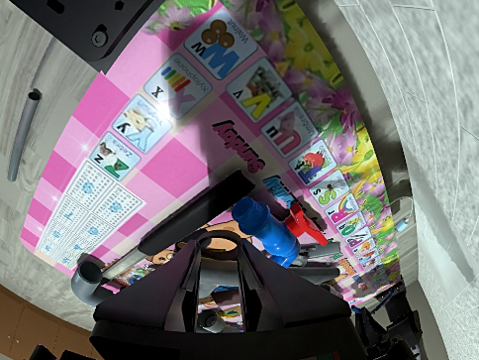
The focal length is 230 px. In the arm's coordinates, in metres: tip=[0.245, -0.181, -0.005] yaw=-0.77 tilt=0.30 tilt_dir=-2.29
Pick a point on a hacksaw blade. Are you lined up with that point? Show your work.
Hacksaw blade: at (158, 243)
Spot straight below the gripper: (218, 202)
Error right in the picture ≈ -0.051 m
Error up in the picture ≈ -0.049 m
Picture right, in the arm's axes = (cos(yaw), sin(yaw)) = (cos(-0.77), sin(-0.77)) = (0.718, -0.696)
Picture up, in the arm's axes = (-sin(yaw), cos(yaw)) = (0.696, 0.718)
Move = error right × picture right + error up × picture up = -0.051 × (0.718, -0.696) + (-0.049) × (0.696, 0.718) = (-0.071, 0.000) m
Target = tip + move = (0.245, -0.181) + (-0.071, 0.000) = (0.174, -0.181) m
Distance to move = √((-0.071)² + 0.000²) = 0.071 m
Lined up (within 0.02 m)? 0.071 ≥ 0.02, so no
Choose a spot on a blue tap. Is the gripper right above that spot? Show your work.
Blue tap: at (271, 231)
Spot straight below the gripper: (218, 202)
Error right in the picture ≈ 0.039 m
Error up in the picture ≈ -0.018 m
Picture right, in the arm's axes = (cos(yaw), sin(yaw)) = (cos(-0.77), sin(-0.77)) = (0.718, -0.696)
Picture up, in the arm's axes = (-sin(yaw), cos(yaw)) = (0.696, 0.718)
Move = error right × picture right + error up × picture up = 0.039 × (0.718, -0.696) + (-0.018) × (0.696, 0.718) = (0.015, -0.040) m
Target = tip + move = (0.245, -0.181) + (0.015, -0.040) = (0.260, -0.221) m
Distance to move = √(0.015² + (-0.040)²) = 0.043 m
Lined up (within 0.02 m)? 0.043 ≥ 0.02, so no
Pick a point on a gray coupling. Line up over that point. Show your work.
Gray coupling: at (219, 326)
Spot straight below the gripper: (218, 202)
Error right in the picture ≈ 0.003 m
Error up in the picture ≈ -0.265 m
Picture right, in the arm's axes = (cos(yaw), sin(yaw)) = (cos(-0.77), sin(-0.77)) = (0.718, -0.696)
Picture up, in the arm's axes = (-sin(yaw), cos(yaw)) = (0.696, 0.718)
Move = error right × picture right + error up × picture up = 0.003 × (0.718, -0.696) + (-0.265) × (0.696, 0.718) = (-0.182, -0.192) m
Target = tip + move = (0.245, -0.181) + (-0.182, -0.192) = (0.063, -0.373) m
Distance to move = √((-0.182)² + (-0.192)²) = 0.265 m
Lined up to begin with (within 0.02 m)? 0.265 ≥ 0.02, so no
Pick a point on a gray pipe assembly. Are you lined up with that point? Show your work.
Gray pipe assembly: at (85, 272)
Spot straight below the gripper: (218, 202)
Error right in the picture ≈ -0.165 m
Error up in the picture ≈ -0.128 m
Picture right, in the arm's axes = (cos(yaw), sin(yaw)) = (cos(-0.77), sin(-0.77)) = (0.718, -0.696)
Picture up, in the arm's axes = (-sin(yaw), cos(yaw)) = (0.696, 0.718)
Move = error right × picture right + error up × picture up = -0.165 × (0.718, -0.696) + (-0.128) × (0.696, 0.718) = (-0.208, 0.023) m
Target = tip + move = (0.245, -0.181) + (-0.208, 0.023) = (0.037, -0.158) m
Distance to move = √((-0.208)² + 0.023²) = 0.209 m
Lined up (within 0.02 m)? 0.209 ≥ 0.02, so no
